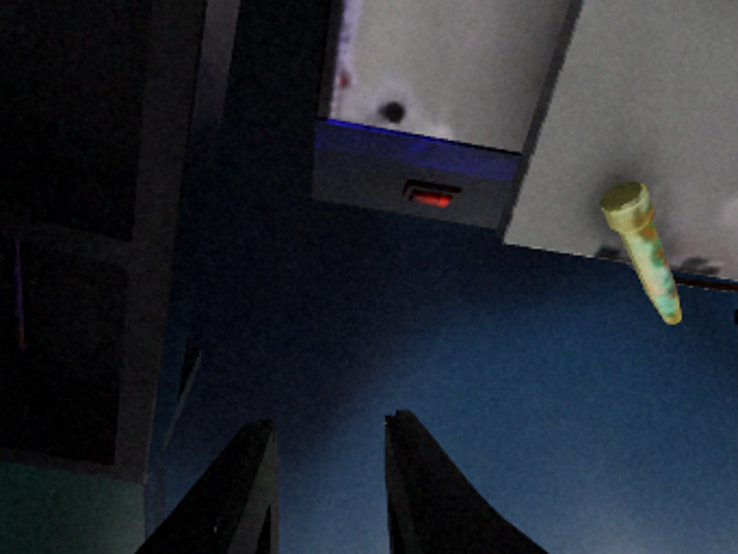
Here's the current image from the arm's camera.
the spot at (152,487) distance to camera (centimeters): 19.3
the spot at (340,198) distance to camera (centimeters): 26.2
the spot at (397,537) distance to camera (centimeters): 8.4
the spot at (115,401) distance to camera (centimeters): 15.6
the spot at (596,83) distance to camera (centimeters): 14.5
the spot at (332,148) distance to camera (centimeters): 21.0
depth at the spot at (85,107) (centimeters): 11.9
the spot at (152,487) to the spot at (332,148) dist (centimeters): 14.5
